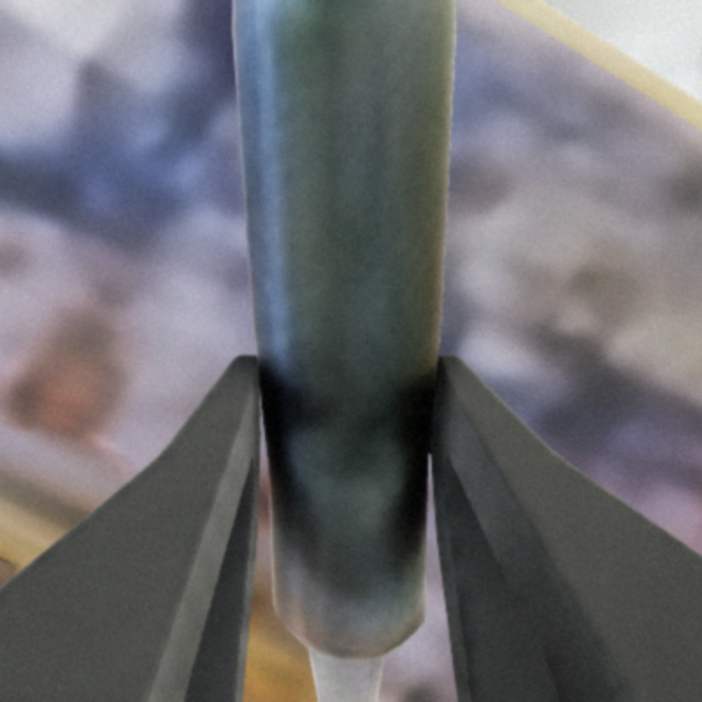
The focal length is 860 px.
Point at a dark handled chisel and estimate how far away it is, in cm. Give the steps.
Position in the image: (334, 465)
Edge pixels: (256, 351), (438, 351)
Size in the image = 438 - 256 = 182 px
Real size ≈ 2.5 cm
Distance = focal length · real size / size in the image = 860 · 2.5 / 182 = 11.8 cm
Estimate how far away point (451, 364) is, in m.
0.117
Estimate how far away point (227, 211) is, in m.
0.145
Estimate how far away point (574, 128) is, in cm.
14.2
